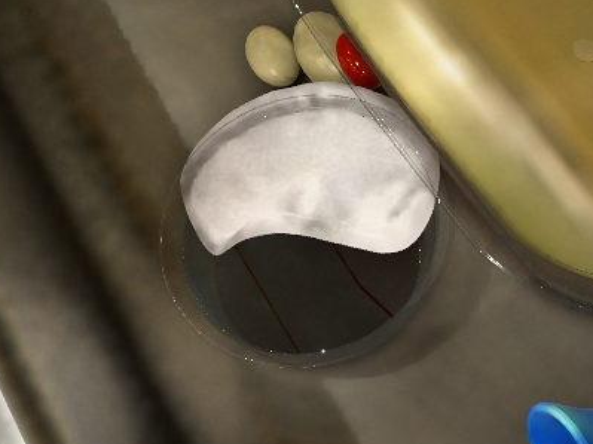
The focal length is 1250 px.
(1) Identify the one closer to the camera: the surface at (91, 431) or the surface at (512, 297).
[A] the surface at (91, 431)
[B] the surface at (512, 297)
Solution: A
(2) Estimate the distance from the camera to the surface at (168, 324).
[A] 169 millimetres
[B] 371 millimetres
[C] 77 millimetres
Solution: B
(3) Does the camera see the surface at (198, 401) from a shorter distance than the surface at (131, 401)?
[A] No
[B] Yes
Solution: A
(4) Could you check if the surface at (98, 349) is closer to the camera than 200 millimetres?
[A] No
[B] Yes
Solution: A
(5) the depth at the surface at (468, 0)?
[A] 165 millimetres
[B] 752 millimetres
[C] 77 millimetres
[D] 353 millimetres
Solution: D
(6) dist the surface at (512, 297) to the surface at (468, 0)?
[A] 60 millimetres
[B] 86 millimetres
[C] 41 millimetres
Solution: B
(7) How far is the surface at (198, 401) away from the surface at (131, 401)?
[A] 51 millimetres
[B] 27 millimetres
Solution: A
